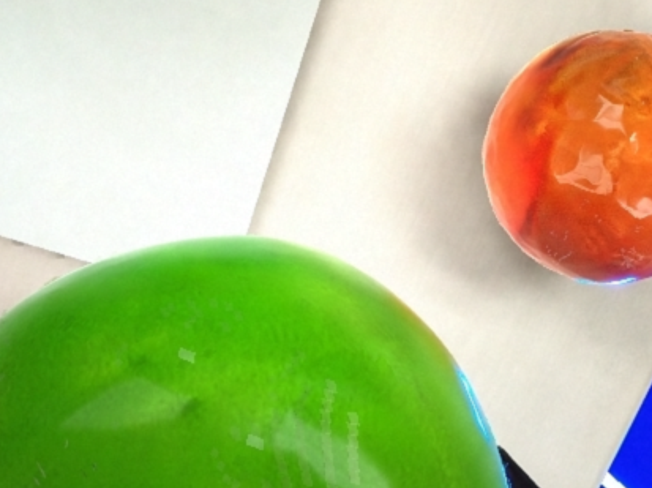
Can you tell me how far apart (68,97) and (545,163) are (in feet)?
0.517

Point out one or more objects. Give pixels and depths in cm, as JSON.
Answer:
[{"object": "orange red fruit", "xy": [600, 190], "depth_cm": 16.7}]

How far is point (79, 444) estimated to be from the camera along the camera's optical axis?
6.1 cm

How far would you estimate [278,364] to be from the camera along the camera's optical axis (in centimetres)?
6.5

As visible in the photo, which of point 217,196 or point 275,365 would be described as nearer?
point 275,365

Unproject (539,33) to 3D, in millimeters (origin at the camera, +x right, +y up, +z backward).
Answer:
(79, 77, -234)

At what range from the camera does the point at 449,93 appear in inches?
9.20

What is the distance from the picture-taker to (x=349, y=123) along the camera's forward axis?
23.2 centimetres

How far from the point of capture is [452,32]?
0.232m

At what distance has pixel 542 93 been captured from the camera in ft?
0.583

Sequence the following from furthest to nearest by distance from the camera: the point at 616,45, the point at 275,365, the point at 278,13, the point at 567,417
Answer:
1. the point at 567,417
2. the point at 278,13
3. the point at 616,45
4. the point at 275,365

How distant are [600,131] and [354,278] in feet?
0.375

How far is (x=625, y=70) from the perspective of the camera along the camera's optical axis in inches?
6.59

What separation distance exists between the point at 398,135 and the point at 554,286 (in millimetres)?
84

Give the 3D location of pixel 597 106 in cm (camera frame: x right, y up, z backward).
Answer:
(7.2, 3.6, -16.7)

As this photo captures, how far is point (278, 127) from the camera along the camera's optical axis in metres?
0.226

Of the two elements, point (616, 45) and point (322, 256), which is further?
point (616, 45)

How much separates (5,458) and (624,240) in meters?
0.158
